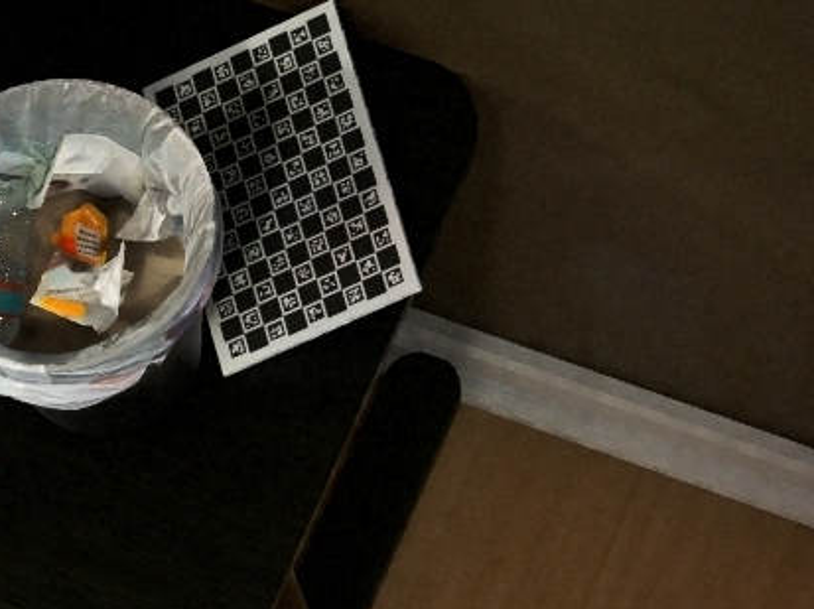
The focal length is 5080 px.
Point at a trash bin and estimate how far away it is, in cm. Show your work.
Position in the image: (152, 142)
Opposite edges: (24, 402), (94, 80)
Apparent size = √((94 - 24)² + (402 - 80)²) = 330 px
Actual size ≈ 28.7 cm
Distance = focal length · actual size / apparent size = 5080 · 28.7 / 330 = 441.8 cm
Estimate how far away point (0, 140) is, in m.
4.41
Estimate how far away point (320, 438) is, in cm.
452.5
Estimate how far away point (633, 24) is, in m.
4.38
